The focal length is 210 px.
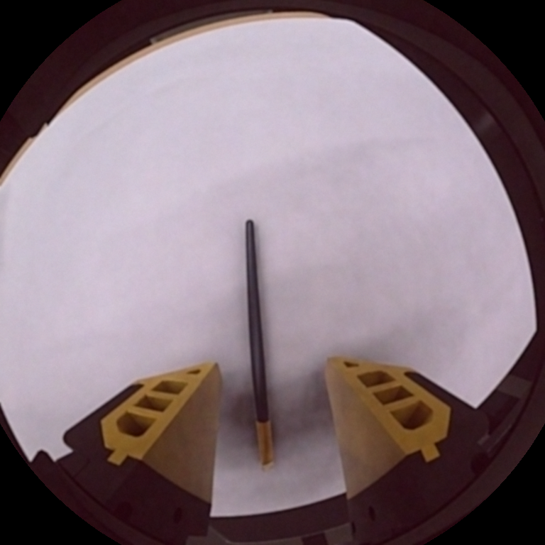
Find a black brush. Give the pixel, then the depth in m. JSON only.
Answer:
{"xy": [255, 322], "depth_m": 0.101}

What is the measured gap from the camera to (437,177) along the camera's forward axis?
0.117 metres

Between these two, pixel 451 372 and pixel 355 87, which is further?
pixel 355 87

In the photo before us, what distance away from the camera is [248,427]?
0.102m

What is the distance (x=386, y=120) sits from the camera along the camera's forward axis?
12.1cm

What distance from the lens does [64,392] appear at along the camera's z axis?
101mm

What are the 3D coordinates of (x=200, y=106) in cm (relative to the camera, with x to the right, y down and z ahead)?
(-5.5, -12.6, 12.2)

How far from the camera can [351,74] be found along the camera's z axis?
12.7 centimetres

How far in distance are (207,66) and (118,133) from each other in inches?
4.09

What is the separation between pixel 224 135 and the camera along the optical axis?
119 mm

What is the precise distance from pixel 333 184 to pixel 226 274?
80 mm

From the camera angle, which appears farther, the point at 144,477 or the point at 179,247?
the point at 179,247

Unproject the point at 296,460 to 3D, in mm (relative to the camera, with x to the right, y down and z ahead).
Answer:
(16, 119, 99)

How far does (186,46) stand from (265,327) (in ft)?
1.025

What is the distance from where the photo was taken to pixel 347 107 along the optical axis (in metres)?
0.122

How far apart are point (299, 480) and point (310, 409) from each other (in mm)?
66

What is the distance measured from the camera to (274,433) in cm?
10.2

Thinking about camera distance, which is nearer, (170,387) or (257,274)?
(170,387)
